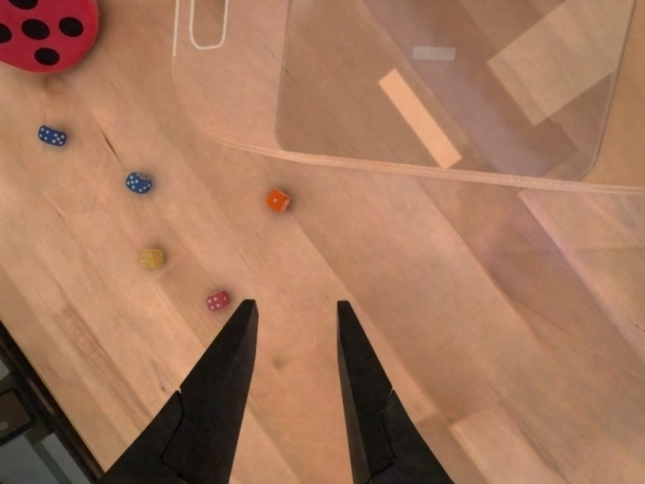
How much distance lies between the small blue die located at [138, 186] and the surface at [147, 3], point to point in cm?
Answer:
15 cm
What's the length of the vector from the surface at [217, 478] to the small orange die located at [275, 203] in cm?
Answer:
18 cm
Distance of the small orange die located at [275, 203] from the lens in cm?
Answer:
23 cm
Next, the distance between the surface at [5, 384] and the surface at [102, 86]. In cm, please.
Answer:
33 cm
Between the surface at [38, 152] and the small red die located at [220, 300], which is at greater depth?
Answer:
the surface at [38, 152]
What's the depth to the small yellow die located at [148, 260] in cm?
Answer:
25 cm
